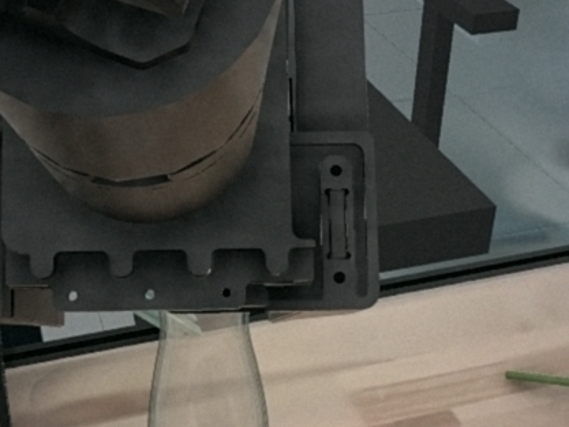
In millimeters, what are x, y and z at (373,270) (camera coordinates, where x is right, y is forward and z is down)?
(24, 252, 16)

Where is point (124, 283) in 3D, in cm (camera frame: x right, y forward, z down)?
(-4.1, 23.5, 1.8)

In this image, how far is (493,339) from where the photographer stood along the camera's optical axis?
1.730 feet

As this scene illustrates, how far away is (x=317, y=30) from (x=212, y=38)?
0.139 metres

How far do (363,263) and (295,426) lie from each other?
230 mm

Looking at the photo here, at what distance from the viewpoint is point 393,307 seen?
1.806 feet

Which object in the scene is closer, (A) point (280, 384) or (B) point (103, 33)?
(B) point (103, 33)

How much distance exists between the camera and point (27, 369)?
49.5 centimetres

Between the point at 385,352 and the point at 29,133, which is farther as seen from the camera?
the point at 385,352

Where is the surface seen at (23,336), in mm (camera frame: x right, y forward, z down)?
(-174, 600, 82)

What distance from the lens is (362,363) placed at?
0.506m

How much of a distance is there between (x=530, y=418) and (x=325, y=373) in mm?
109

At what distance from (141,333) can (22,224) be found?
306 millimetres

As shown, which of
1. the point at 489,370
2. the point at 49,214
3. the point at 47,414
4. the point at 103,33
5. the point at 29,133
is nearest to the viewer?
the point at 103,33

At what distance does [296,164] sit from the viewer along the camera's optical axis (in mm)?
257

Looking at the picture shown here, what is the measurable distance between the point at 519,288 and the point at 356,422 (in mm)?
162

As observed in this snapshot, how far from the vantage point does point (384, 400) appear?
1.578 ft

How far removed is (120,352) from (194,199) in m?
0.312

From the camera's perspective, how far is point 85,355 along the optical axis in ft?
1.661

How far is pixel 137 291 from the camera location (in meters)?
0.235

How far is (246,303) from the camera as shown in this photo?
24.2 centimetres

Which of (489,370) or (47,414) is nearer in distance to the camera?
(47,414)

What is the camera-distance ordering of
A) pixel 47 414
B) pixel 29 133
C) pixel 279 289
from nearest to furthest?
1. pixel 29 133
2. pixel 279 289
3. pixel 47 414
